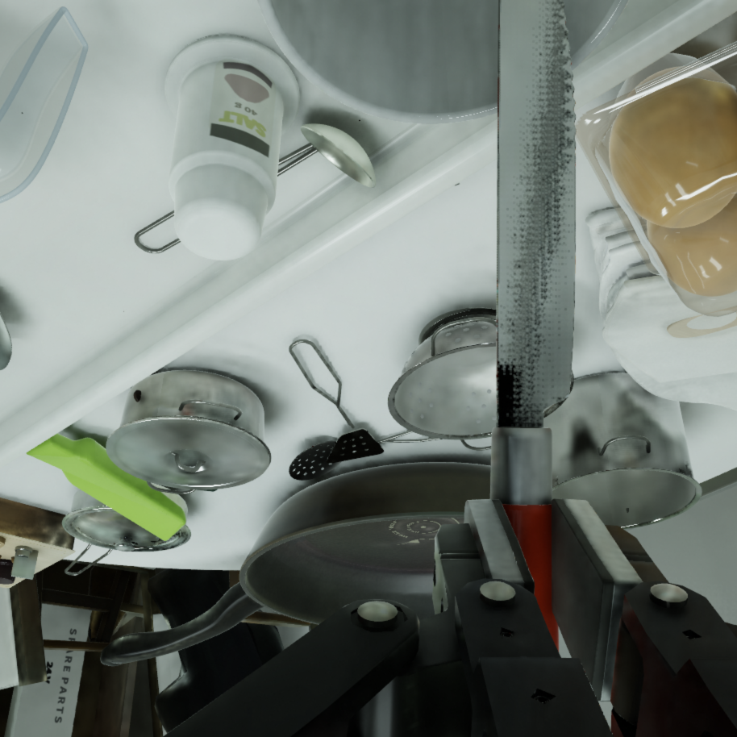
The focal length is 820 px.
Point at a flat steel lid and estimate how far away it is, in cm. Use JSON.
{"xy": [205, 455], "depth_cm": 50.7}
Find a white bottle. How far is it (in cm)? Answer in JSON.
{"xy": [244, 118], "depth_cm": 28.2}
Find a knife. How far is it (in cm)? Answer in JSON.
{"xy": [544, 243], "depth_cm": 16.6}
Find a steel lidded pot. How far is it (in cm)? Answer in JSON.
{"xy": [228, 409], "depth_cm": 48.6}
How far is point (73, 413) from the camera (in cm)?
48.1
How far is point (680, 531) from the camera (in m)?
1.09
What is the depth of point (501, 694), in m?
0.09
